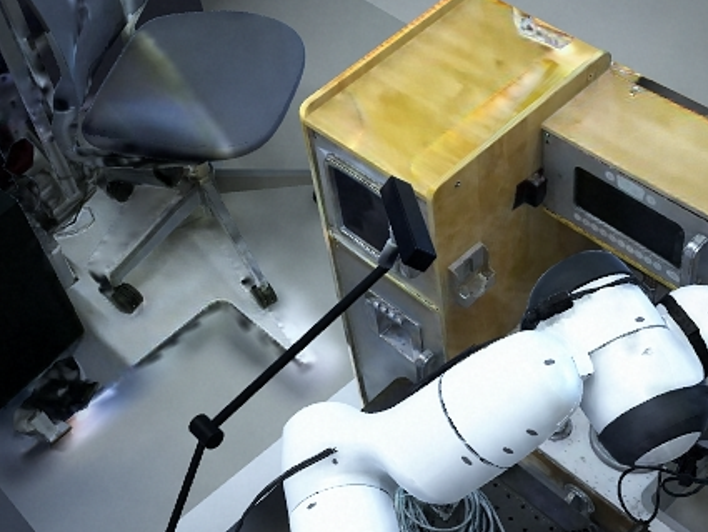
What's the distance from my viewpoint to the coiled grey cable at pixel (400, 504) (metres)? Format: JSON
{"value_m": 1.61}

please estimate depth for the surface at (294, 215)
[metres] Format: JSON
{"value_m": 3.06}

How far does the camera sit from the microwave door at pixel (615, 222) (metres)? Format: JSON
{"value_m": 1.78}

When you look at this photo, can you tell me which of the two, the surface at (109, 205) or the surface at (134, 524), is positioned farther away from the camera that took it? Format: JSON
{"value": "surface at (109, 205)"}

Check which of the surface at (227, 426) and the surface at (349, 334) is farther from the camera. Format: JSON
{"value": "surface at (227, 426)"}

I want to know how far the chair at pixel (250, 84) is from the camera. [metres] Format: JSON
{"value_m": 2.62}

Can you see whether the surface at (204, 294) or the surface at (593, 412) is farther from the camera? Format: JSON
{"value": "surface at (204, 294)"}

